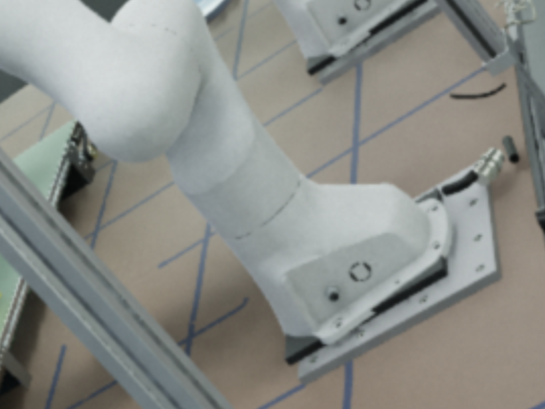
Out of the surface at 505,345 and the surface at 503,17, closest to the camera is the surface at 505,345.
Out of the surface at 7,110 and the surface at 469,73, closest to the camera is the surface at 469,73.
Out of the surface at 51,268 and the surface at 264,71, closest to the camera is the surface at 51,268.
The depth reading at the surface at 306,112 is 2.5 m.
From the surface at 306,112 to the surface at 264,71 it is 0.3 m.
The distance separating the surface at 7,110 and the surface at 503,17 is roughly 1.5 m.
